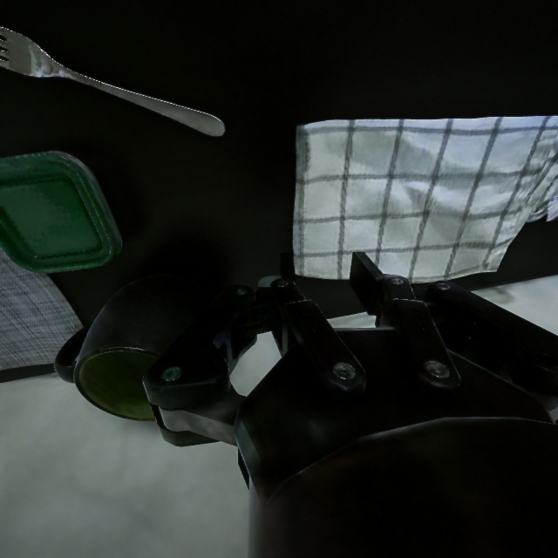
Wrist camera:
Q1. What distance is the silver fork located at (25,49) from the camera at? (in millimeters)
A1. The camera is 179 millimeters from the silver fork located at (25,49).

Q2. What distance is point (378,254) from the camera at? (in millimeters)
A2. The camera is 271 millimeters from point (378,254).

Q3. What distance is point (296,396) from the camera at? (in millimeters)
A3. The camera is 73 millimeters from point (296,396).

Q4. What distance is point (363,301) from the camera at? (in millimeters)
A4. The camera is 149 millimeters from point (363,301).

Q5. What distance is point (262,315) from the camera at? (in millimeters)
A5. The camera is 120 millimeters from point (262,315).

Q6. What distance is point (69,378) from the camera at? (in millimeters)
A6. The camera is 222 millimeters from point (69,378).

